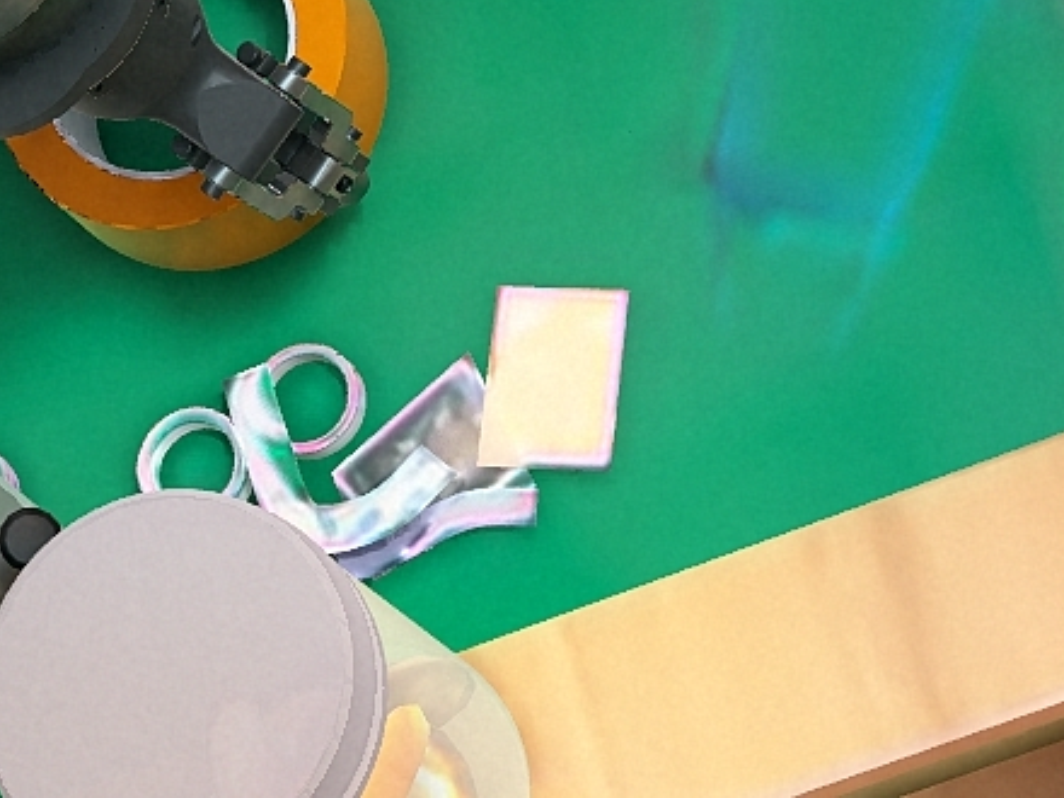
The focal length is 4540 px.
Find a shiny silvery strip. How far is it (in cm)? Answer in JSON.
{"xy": [434, 436], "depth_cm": 132.0}
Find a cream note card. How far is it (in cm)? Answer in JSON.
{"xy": [540, 334], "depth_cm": 131.9}
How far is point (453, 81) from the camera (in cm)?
135.5
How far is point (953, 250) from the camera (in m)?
1.293
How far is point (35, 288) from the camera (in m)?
1.374
